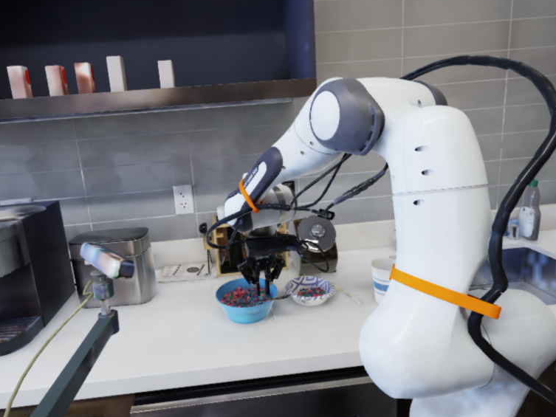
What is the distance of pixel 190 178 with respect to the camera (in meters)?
1.311

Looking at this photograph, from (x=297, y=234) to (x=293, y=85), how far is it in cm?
48.6

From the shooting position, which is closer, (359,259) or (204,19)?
(204,19)

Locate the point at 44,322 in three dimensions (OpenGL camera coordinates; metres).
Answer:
(-0.672, -0.329, -0.999)

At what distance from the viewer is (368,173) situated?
1.416m

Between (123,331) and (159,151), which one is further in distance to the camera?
(159,151)

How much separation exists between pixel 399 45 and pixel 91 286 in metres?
1.327

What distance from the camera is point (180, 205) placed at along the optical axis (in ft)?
4.343

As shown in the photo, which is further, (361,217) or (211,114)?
(361,217)

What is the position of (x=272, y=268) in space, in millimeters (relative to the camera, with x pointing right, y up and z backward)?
(-23, -212, -1304)

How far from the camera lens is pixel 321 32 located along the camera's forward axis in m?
1.253

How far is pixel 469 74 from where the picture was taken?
137.9 centimetres

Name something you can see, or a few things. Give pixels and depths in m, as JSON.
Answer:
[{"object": "pod coffee machine", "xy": [10, 240], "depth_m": 0.875}, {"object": "blue bowl", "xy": [249, 318], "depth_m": 0.976}, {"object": "purple patterned paper bowl", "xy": [300, 282], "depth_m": 1.168}]

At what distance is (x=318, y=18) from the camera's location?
123.9cm

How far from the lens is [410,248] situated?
1.528ft

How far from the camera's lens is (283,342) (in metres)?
0.915

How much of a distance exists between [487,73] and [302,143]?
1104mm

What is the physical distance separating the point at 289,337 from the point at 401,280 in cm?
53.5
